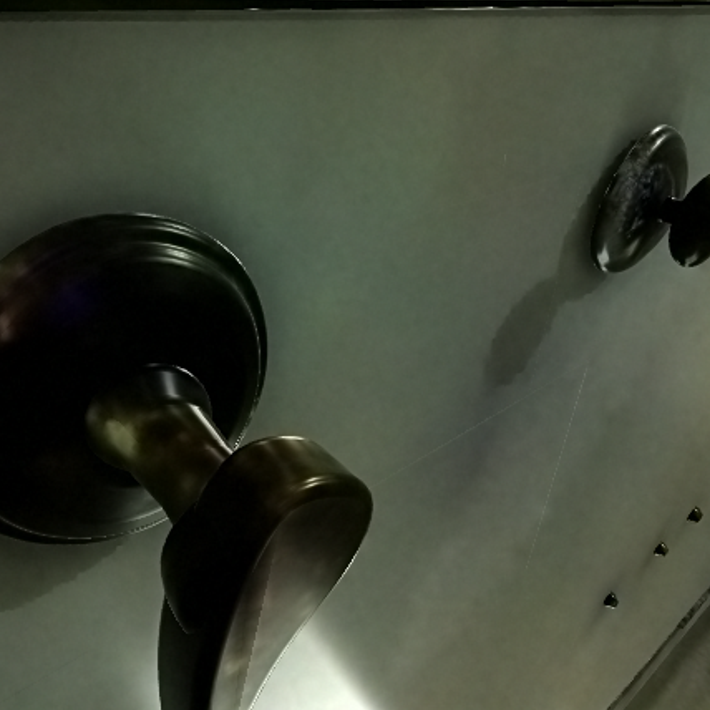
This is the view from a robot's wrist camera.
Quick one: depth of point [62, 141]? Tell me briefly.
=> The distance between the lens and point [62, 141] is 0.081 metres.
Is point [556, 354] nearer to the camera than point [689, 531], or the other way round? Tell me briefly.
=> Between point [556, 354] and point [689, 531], the nearer to the camera turns out to be point [556, 354].
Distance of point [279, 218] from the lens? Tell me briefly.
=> Looking through the camera, point [279, 218] is about 0.116 metres away.
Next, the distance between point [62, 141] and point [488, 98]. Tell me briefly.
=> The estimated distance from point [488, 98] to point [62, 141] is 0.106 metres.
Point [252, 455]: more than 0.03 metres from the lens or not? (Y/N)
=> Y
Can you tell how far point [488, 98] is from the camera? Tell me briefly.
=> Seen from the camera, point [488, 98] lies at a depth of 0.144 metres.
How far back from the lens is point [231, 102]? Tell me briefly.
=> Looking through the camera, point [231, 102] is about 0.097 metres away.
